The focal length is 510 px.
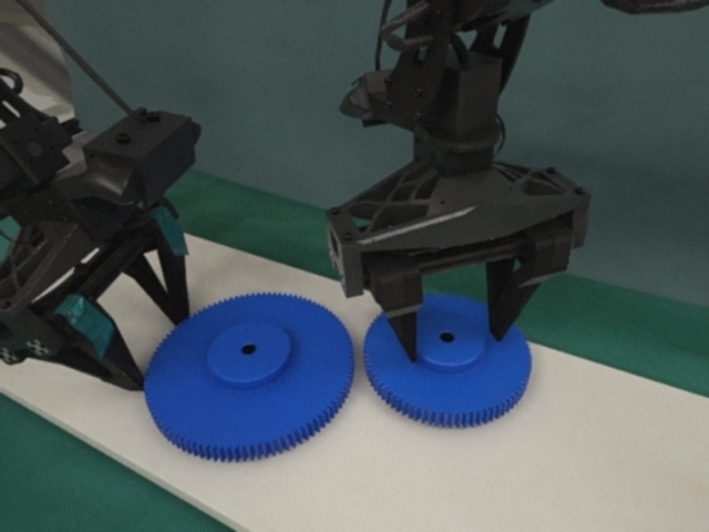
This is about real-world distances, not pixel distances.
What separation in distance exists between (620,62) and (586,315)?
20.4cm

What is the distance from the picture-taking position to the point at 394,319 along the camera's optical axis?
0.312m

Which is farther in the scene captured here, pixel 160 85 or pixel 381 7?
pixel 160 85

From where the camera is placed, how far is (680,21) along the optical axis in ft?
1.183

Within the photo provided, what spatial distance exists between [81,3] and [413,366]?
669 millimetres

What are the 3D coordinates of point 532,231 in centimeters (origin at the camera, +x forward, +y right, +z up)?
(30.4, 10.6, 2.1)

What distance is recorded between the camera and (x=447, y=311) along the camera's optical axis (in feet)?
1.315

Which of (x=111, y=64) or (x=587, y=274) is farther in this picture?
(x=111, y=64)

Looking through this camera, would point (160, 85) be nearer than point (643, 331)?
No

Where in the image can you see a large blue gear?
[285, 357]

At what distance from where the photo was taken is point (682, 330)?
0.420 meters

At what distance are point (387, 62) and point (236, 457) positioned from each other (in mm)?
365

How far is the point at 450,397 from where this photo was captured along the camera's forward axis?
13.20 inches

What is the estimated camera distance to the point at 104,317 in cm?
31.6

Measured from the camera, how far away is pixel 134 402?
36.0 centimetres

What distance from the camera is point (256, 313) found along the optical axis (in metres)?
0.409

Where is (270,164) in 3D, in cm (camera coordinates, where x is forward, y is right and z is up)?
(61.8, -10.1, 12.3)

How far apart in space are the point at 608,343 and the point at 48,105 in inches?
45.32
